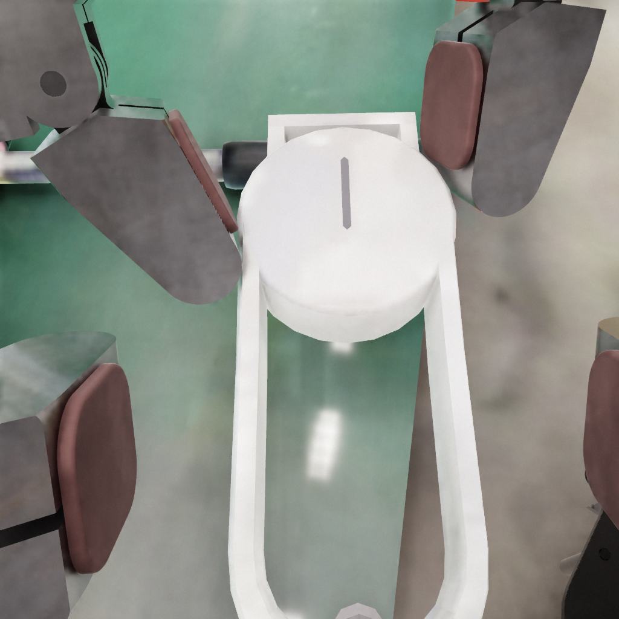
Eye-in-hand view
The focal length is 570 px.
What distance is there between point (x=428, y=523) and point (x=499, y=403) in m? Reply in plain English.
Close to 0.248 m.
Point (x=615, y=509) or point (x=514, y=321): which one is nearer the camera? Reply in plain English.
It looks like point (x=615, y=509) is nearer.
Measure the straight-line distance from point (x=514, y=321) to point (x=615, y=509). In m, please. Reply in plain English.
It comes to 1.053 m.
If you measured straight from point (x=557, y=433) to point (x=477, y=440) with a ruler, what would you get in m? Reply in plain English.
0.137 m or so.
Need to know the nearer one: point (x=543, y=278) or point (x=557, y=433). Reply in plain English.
Point (x=557, y=433).
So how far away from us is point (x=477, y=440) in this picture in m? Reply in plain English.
Around 0.983 m.
